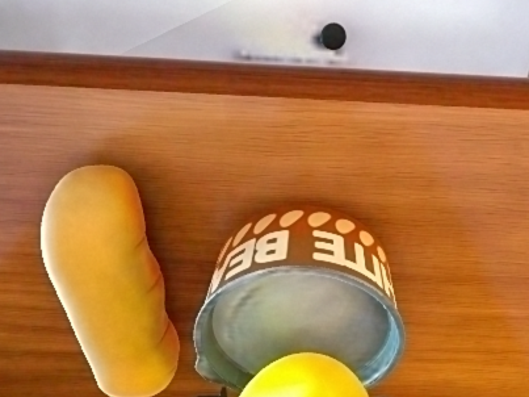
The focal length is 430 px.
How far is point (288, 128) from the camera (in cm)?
12.9
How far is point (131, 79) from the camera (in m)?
0.12
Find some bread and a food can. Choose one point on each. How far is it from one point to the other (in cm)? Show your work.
Bread: pixel (92, 259), depth ≈ 11.6 cm
Food can: pixel (323, 237), depth ≈ 13.0 cm
Offset across the image ≈ 6.3 cm
Depth offset = 13.0 - 11.6 = 1.4 cm
Total distance = sqrt(offset across the image^2 + depth offset^2) = sqrt(6.3^2 + 1.4^2) = 6.5 cm
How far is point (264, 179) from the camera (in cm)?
13.9
